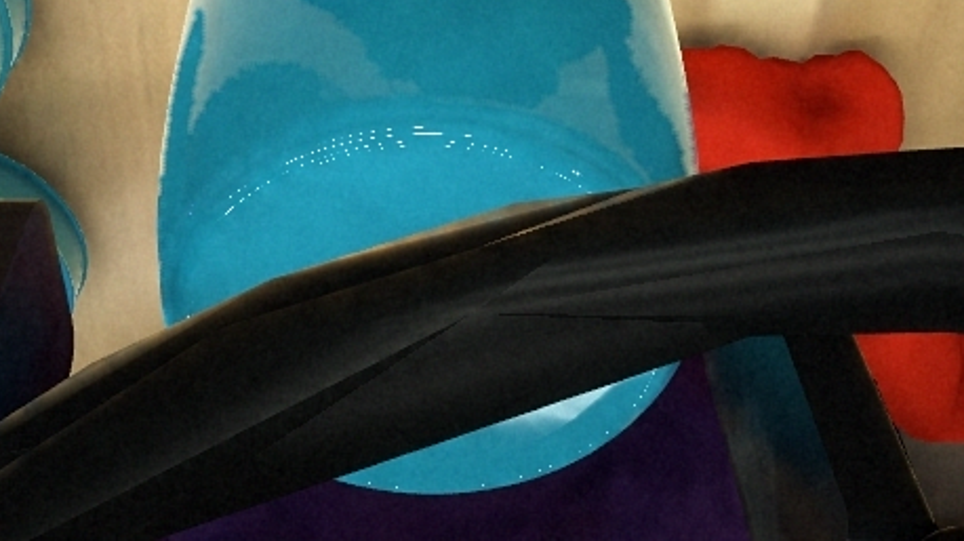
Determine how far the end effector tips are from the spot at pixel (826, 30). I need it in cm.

19.7

